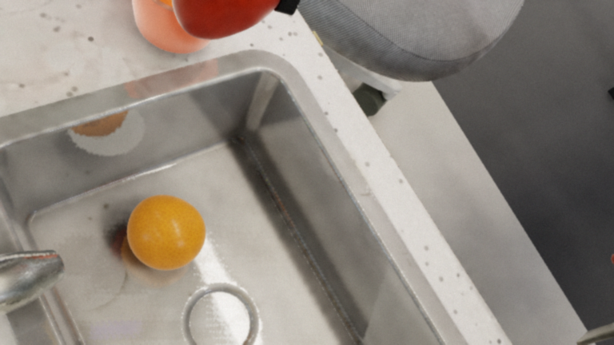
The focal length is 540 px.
> Looking at this photo, what's the depth of the point at column 389, row 319?
0.308 m.
> How far into the scene is the orange fruit at column 176, row 236, counting from the camera?
0.283 m.
> Which is closest to the camera between the point at column 127, row 256 and the point at column 510, row 182?
The point at column 127, row 256.
> The point at column 210, row 105 is it farther from camera than the point at column 518, row 344? Return a boolean.
False
> Tell me the distance from the camera to the point at column 308, row 204.
0.334 m.
